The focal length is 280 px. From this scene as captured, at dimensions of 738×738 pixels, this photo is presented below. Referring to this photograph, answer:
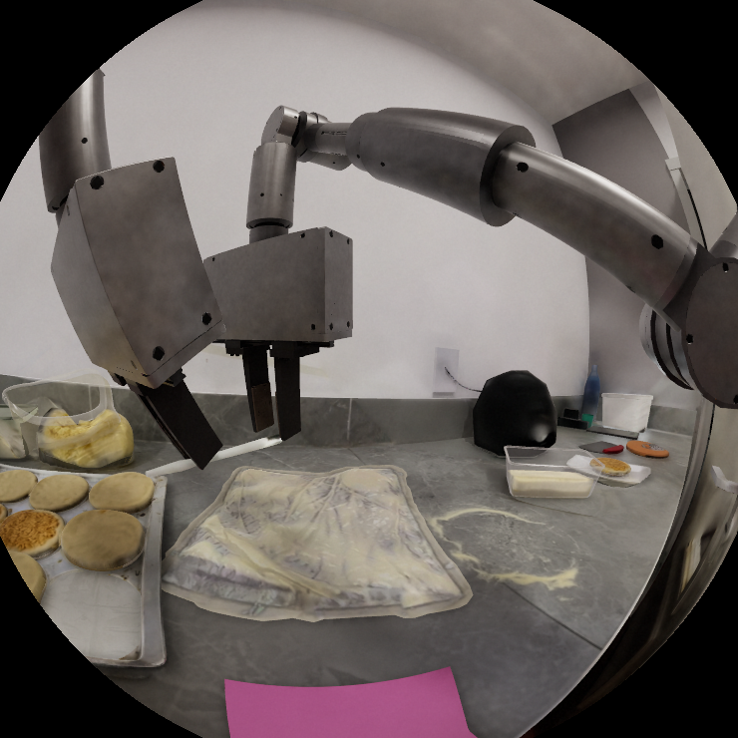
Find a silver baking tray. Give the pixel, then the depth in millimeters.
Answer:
(135, 580), 127 millimeters

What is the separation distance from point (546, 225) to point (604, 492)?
51.4 centimetres

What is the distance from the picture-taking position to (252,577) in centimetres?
17.7

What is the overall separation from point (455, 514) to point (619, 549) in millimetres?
239

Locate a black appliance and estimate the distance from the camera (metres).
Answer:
[508, 406], 0.626 metres

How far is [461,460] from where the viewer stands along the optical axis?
563mm

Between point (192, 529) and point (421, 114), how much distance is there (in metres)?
0.413

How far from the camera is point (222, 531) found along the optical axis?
22.6cm

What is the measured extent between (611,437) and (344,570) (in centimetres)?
100.7

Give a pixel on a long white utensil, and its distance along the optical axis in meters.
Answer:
[274,438], 0.249 meters

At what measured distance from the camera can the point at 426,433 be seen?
700 mm

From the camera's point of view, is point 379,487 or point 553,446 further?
point 553,446

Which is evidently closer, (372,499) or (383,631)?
(383,631)

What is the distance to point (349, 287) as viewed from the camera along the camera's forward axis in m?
0.217

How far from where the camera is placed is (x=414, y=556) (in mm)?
233

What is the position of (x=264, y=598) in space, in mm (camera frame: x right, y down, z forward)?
(-85, 188, 162)

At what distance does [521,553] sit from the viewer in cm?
23.2

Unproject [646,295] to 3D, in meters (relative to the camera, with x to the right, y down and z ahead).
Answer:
(0.108, -0.028, 0.067)

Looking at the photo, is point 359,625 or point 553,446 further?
point 553,446

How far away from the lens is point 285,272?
0.194 m
